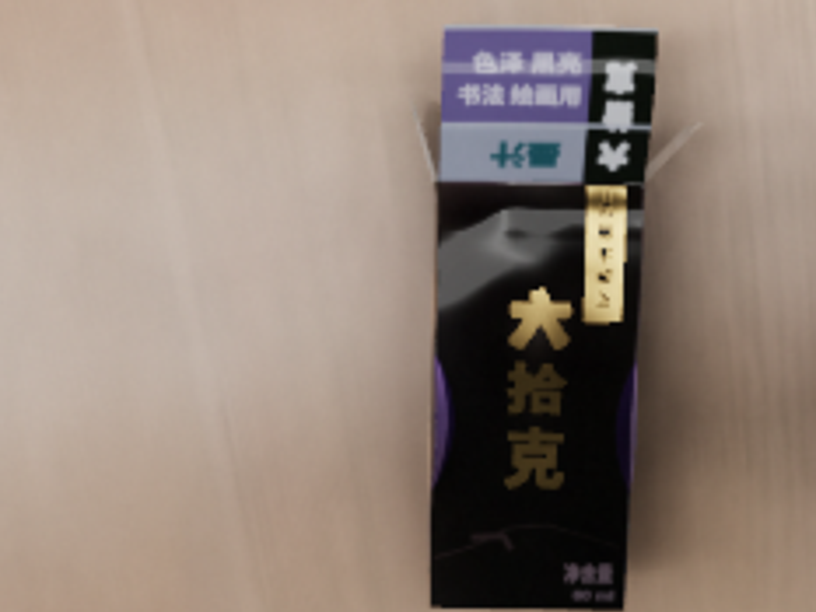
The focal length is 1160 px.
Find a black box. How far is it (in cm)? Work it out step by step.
Location: (513, 375)
Opposite edges: (555, 25), (555, 607)
Apparent size = 607 - 25 = 582 px
Actual size ≈ 14.1 cm
Distance = focal length × actual size / apparent size = 1160 × 14.1 / 582 = 28.1 cm
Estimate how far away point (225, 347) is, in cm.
31.5
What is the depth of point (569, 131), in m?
0.269
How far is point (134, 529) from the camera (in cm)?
32.4
